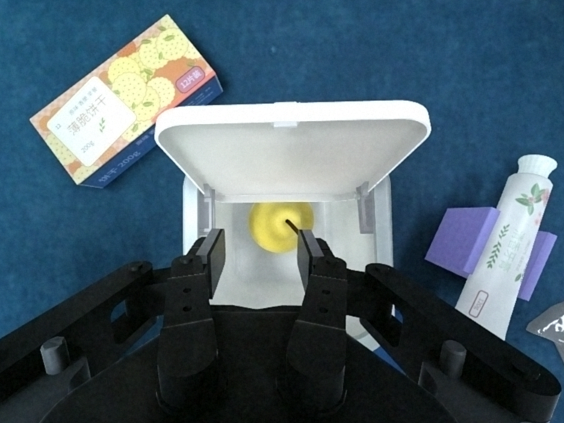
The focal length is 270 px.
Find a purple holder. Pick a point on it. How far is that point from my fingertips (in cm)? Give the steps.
Where the fingertips would meet: at (261, 248), depth ≈ 15.2 cm
Purple holder: at (467, 224), depth ≈ 29.9 cm
Forward = object depth − fingertip depth = 29.9 − 15.2 = 14.7 cm
Right of the fingertips ≈ 22.4 cm
Down from the fingertips ≈ -0.2 cm
Total distance = √(forward² + right² + down²) = √(14.7² + 22.4² + (-0.2)²) = 26.8 cm
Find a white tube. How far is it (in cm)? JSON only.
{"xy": [513, 239], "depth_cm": 27.0}
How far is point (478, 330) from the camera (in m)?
0.07
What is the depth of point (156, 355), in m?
0.07
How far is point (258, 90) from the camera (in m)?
0.36
